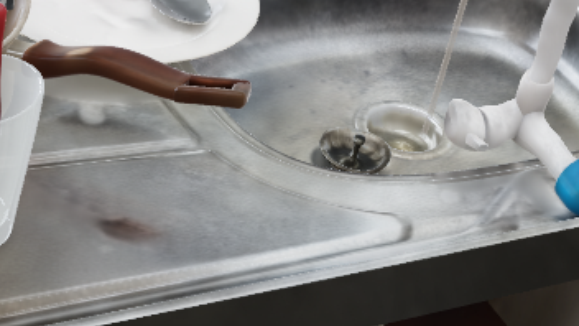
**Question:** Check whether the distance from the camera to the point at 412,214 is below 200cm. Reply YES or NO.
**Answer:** YES

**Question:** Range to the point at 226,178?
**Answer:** 96.9cm

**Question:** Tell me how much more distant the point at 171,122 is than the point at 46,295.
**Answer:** 17.6cm

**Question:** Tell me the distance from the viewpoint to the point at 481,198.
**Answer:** 100.5cm

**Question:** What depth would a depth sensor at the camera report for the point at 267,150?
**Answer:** 101.7cm

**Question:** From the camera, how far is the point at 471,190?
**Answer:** 101.1cm

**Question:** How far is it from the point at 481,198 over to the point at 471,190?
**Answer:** 1.1cm

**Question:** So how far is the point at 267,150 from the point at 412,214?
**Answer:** 12.8cm

